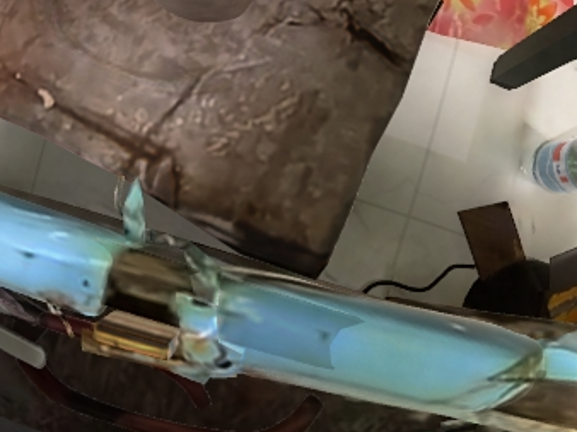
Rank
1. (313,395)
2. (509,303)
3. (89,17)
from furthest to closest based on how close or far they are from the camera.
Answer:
(509,303) → (313,395) → (89,17)

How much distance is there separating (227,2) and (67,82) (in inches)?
2.40

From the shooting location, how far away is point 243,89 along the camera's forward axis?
0.522 feet

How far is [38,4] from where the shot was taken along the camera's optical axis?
15.7 centimetres

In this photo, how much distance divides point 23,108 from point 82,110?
0.075 feet

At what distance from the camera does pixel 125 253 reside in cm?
12.9

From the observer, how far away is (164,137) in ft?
0.520

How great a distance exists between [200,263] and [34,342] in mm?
94

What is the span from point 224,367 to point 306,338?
24 millimetres

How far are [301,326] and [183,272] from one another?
0.034 m

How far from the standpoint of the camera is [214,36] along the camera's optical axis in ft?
0.520

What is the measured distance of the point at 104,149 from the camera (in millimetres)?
158

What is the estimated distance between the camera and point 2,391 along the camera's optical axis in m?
0.183

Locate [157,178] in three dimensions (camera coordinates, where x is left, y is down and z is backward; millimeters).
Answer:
(41, -12, -159)

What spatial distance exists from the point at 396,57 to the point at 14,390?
0.194 metres

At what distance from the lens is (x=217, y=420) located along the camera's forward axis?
0.184 m

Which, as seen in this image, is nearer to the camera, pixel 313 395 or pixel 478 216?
pixel 313 395

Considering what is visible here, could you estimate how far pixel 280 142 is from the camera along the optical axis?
0.159m

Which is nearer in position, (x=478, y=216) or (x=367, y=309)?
(x=367, y=309)

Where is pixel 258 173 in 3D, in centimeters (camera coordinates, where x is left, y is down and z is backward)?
(0.9, -1.3, -15.9)

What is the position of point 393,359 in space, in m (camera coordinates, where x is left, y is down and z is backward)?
(-0.028, 0.037, -0.128)

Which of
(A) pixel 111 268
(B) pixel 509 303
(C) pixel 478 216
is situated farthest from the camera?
(C) pixel 478 216

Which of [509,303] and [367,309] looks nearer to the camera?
[367,309]
